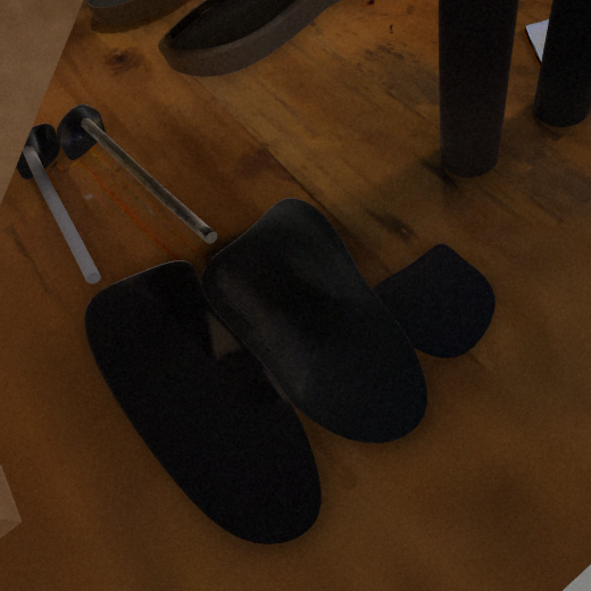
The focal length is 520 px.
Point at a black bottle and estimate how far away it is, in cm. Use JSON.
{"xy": [587, 32], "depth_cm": 29.3}
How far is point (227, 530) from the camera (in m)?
0.26
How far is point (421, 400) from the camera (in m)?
0.27
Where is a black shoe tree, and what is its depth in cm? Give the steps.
Location: (171, 356)
Endpoints: (150, 450), (265, 366)
Span in the image = √((265 − 150)² + (450 − 366)²) = 142 px
True span ≈ 7.8 cm
Distance from the camera = focal length × true span ÷ span in the image = 520 × 7.8 ÷ 142 = 28.6 cm
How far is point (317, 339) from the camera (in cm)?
29.0
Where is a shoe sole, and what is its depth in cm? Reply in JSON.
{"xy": [265, 19], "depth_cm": 45.2}
